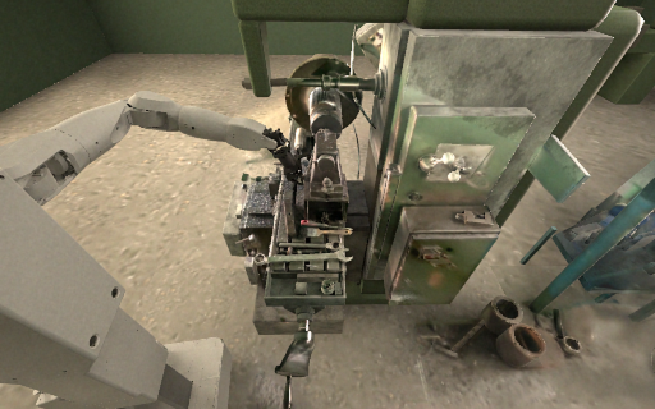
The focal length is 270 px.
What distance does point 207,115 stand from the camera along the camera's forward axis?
0.91m

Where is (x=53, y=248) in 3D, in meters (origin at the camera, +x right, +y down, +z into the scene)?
(-0.545, 0.088, 0.535)

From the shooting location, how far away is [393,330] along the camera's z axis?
1695mm

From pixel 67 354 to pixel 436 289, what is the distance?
4.215ft

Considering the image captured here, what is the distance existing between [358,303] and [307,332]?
1086 millimetres

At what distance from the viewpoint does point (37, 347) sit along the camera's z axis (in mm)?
531

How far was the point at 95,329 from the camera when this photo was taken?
2.040 ft

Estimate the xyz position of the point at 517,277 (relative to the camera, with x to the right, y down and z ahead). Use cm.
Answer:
(139.6, 54.0, 197.6)

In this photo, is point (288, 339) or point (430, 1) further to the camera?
point (288, 339)

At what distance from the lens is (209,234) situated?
222.6 centimetres

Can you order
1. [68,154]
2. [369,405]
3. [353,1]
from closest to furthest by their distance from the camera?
[68,154] < [353,1] < [369,405]

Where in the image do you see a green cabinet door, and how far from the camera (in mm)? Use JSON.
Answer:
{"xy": [435, 276], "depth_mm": 1193}

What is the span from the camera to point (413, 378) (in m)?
1.51

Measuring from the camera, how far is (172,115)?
0.90 meters

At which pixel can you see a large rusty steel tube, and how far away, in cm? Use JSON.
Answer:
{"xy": [522, 353], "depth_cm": 145.9}

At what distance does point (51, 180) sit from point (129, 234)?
1877mm

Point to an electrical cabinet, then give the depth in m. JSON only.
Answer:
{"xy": [421, 216], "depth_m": 1.062}

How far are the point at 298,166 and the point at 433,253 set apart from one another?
631mm

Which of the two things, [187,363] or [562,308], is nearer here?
[187,363]

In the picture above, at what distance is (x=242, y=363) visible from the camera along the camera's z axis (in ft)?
5.08
